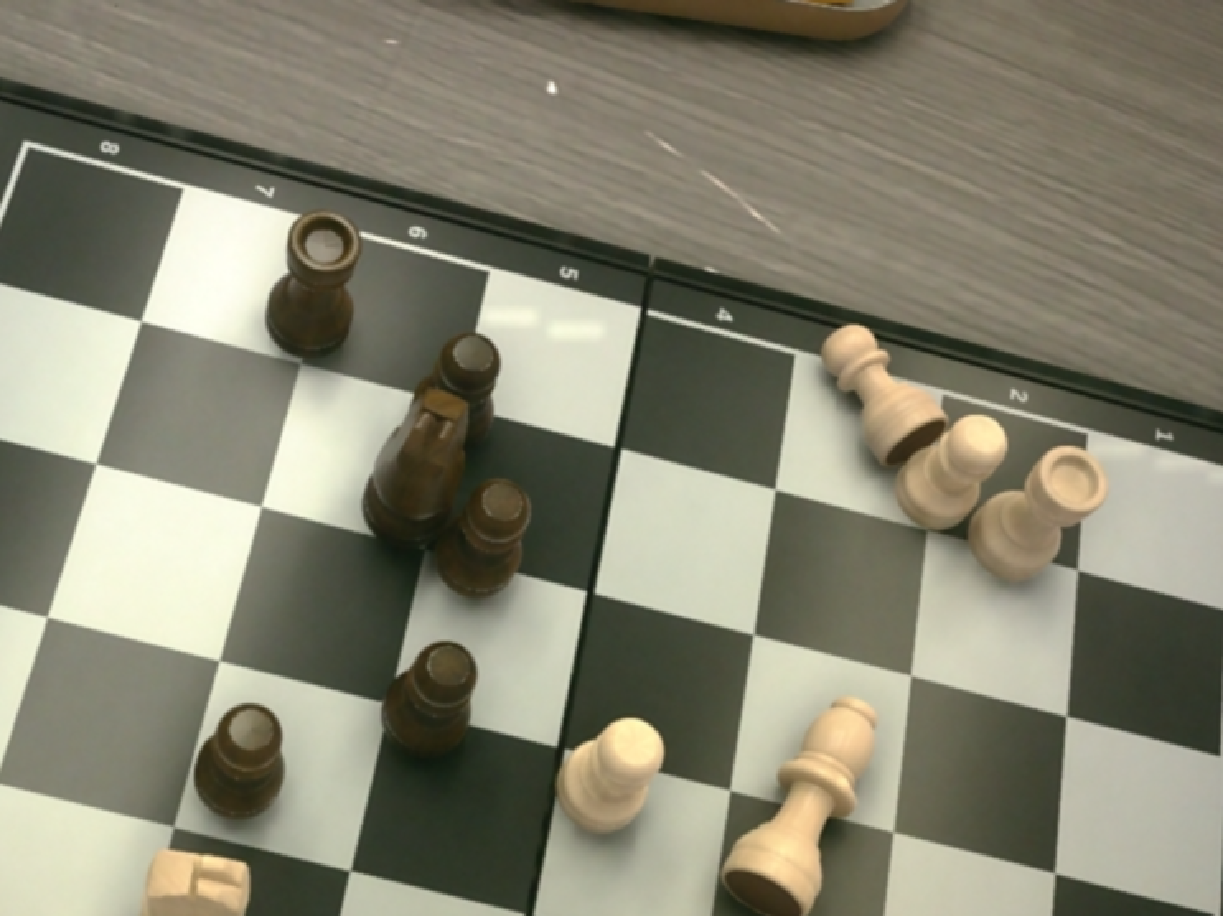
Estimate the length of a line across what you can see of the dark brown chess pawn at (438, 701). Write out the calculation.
Real size ~ 1.5 cm
Edges: (394, 679), (471, 718)
Size in the image = sqrt((471 - 394)**2 + (718 - 679)**2) = 86 px
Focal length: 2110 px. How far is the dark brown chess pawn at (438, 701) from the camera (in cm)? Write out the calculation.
Distance = focal length * real size / size in the image = 2110 * 1.5 / 86 = 36.8 cm
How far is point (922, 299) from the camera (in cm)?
46.1
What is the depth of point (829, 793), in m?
0.377
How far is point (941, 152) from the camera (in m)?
0.478
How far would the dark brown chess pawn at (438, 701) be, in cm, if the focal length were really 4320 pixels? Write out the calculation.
Distance = focal length * real size / size in the image = 4320 * 1.5 / 86 = 75.3 cm
